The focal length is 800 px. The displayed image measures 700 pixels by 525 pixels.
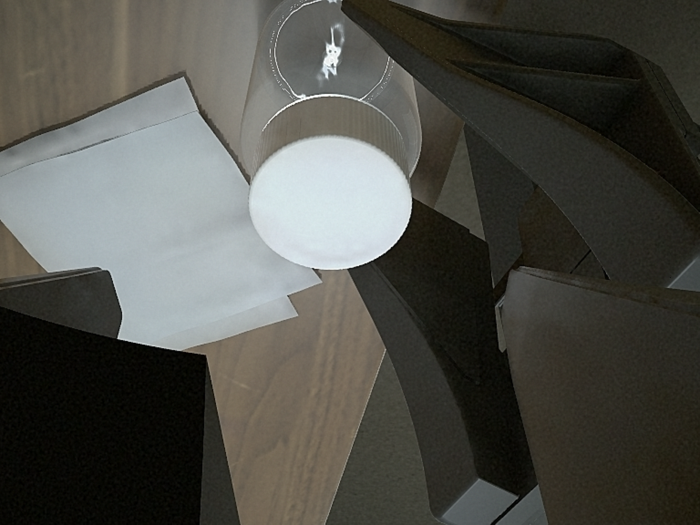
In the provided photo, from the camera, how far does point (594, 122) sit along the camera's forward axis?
20.7cm

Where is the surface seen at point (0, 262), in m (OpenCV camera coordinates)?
(-0.130, 0.000, 0.299)

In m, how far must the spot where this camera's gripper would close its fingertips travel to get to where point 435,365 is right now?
0.08

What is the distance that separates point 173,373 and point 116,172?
0.26 m

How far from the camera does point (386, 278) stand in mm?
213

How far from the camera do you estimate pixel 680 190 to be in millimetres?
164

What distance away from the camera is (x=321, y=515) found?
16.22 inches

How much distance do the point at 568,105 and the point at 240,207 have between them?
0.12 m

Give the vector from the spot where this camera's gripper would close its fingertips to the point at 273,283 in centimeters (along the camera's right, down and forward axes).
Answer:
(-2.2, 0.3, 16.9)

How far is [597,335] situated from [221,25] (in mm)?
181

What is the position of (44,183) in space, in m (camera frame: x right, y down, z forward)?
(-0.104, -0.027, 0.272)

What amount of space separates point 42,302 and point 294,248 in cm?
8.9

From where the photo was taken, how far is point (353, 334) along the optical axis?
1.064ft

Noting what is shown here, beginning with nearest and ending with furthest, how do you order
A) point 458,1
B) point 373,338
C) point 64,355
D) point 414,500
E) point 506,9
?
1. point 64,355
2. point 458,1
3. point 373,338
4. point 506,9
5. point 414,500

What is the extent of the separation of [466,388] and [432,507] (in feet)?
0.10

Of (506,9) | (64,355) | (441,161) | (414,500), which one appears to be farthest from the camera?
(414,500)

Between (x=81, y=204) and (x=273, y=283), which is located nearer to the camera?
(x=81, y=204)

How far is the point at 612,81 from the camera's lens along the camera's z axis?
20.0 centimetres

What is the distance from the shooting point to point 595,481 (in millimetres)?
90

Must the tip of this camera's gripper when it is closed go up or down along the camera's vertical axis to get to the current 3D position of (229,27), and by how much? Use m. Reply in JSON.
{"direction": "up", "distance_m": 0.074}

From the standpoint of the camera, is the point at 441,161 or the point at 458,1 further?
the point at 441,161

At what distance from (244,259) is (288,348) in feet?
0.17

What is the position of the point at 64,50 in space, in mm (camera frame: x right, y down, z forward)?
(-87, -64, 243)

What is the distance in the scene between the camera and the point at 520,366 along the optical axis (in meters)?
0.12

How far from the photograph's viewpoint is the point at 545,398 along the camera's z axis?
109 millimetres

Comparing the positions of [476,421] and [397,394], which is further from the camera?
[397,394]

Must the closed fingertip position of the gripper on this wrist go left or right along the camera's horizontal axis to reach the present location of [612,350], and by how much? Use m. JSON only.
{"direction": "right", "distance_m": 0.034}
